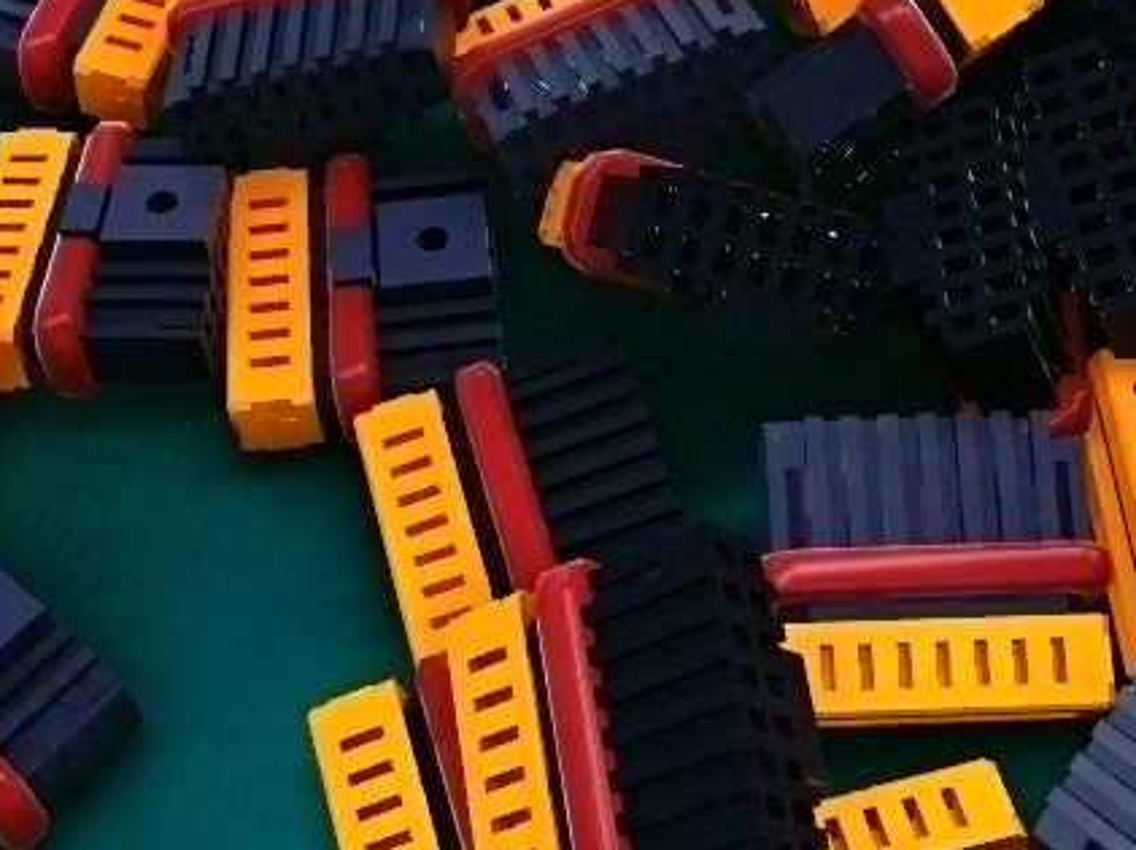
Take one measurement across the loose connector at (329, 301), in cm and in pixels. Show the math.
Physical size ≈ 3.1 cm
Opposite edges: (227, 305), (498, 295)
Size in pixels = √((498 − 227)² + (305 − 295)²) = 271 px
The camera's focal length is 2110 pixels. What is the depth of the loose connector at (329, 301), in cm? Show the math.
Distance = focal length × physical size ÷ size in pixels = 2110 × 3.1 ÷ 271 = 24.1 cm
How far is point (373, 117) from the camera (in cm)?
24.1
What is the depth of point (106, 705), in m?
0.210
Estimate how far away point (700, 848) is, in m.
0.174
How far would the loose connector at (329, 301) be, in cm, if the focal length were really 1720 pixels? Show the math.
Distance = focal length × physical size ÷ size in pixels = 1720 × 3.1 ÷ 271 = 19.7 cm
